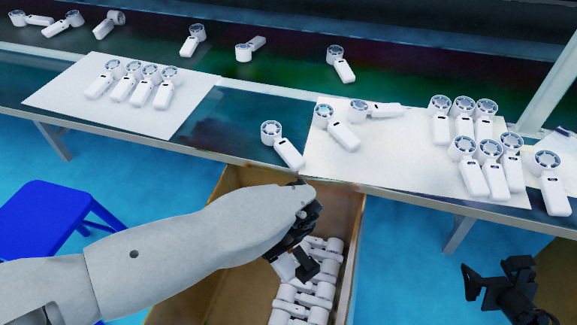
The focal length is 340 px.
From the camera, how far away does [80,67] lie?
1.243 metres

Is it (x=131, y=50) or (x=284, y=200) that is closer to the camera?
(x=284, y=200)

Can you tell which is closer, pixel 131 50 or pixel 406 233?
pixel 131 50

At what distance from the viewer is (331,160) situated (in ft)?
2.991

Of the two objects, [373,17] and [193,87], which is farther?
[373,17]

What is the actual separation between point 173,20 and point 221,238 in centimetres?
131.0

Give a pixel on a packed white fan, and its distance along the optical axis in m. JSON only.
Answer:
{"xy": [318, 315], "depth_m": 0.981}

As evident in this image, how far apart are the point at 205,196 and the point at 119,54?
0.747 m

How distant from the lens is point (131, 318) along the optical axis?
4.363 feet

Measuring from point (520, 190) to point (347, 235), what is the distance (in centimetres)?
49.7

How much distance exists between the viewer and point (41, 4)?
1.630 metres

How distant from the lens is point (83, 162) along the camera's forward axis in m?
1.892

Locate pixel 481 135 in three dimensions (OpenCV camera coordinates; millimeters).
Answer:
(520, -72, 921)

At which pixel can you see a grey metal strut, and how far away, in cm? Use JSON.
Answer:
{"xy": [551, 94], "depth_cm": 86.6}

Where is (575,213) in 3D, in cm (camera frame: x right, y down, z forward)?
(66.1, 11.7, 79.0)

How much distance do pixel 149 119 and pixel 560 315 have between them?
1.390m

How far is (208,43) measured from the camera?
4.427 feet

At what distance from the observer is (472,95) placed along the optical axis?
3.582 feet

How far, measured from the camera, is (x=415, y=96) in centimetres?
109.5
